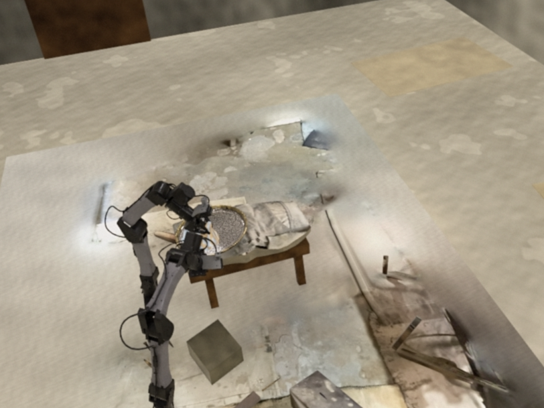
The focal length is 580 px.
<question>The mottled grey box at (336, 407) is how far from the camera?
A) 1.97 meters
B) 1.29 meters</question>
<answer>A)</answer>
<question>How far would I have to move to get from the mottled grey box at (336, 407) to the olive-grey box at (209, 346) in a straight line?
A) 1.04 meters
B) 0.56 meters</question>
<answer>B)</answer>
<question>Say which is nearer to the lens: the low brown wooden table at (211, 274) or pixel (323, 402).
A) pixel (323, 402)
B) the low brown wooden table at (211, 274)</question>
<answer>A)</answer>
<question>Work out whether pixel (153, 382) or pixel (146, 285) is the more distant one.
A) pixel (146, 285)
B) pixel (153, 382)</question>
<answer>A)</answer>
